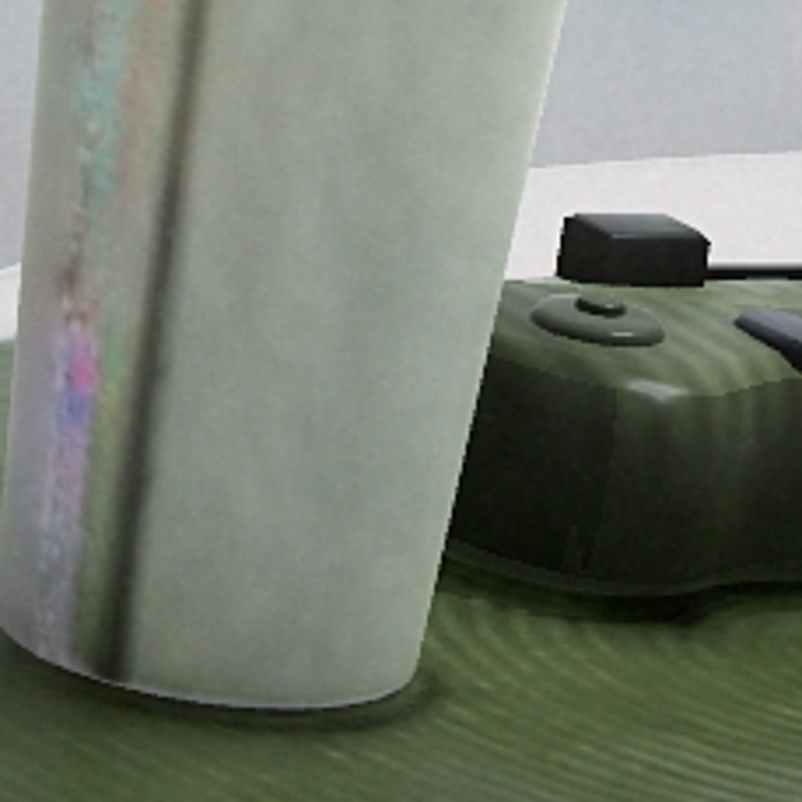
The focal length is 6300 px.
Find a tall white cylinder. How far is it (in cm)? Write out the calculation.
Position in the image: (285, 460)
Endpoints: (35, 81), (531, 143)
Size in pixels = sqrt((531 - 35)^2 + (143 - 81)^2) = 500 px
Physical size ≈ 7.1 cm
Distance from the camera = focal length * physical size / size in pixels = 6300 * 7.1 / 500 = 89.5 cm
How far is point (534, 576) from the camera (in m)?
0.980
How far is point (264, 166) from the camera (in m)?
0.875
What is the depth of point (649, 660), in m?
0.953
